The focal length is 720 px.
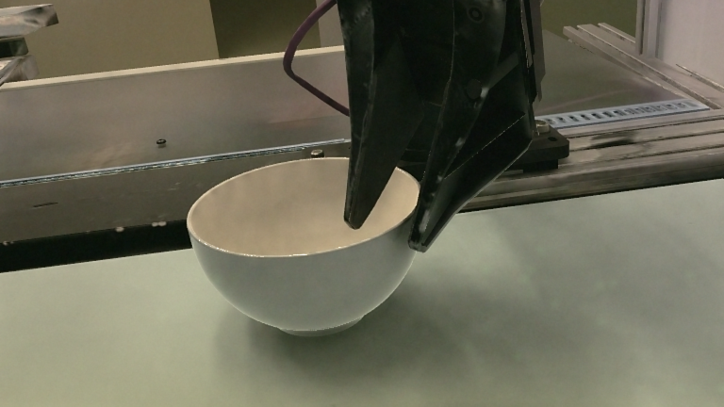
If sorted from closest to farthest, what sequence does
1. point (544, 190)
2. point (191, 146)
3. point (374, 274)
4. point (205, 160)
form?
point (374, 274) < point (544, 190) < point (205, 160) < point (191, 146)

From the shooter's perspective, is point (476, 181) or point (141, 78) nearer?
point (476, 181)

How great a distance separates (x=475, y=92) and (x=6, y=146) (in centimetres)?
59.0

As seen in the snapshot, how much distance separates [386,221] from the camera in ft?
1.326

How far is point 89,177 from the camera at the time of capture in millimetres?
609

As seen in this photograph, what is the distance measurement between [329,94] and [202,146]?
0.183m

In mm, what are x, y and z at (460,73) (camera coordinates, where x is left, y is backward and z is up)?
(-40, -292, 52)

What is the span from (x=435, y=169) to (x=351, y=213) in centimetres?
4.9

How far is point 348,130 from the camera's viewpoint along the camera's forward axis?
67.1cm

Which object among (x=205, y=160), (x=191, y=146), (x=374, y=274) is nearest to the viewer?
(x=374, y=274)

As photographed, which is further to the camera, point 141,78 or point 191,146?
point 141,78

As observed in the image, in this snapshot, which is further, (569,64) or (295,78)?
(569,64)

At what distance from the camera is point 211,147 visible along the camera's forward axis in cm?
66.2

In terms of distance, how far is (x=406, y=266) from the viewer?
0.348m

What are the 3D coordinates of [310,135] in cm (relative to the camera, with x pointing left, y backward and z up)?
(4.8, -66.8, 6.3)

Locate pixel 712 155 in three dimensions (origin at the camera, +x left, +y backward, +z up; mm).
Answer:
(-263, -541, 36)

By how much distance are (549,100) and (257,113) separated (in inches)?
11.61

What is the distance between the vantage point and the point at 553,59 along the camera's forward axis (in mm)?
848

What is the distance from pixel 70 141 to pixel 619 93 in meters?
0.543

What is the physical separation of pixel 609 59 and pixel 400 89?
1.929 feet

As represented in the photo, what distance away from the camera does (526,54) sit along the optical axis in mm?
294

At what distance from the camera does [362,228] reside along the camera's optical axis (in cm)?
41.4

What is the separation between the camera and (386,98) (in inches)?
12.96
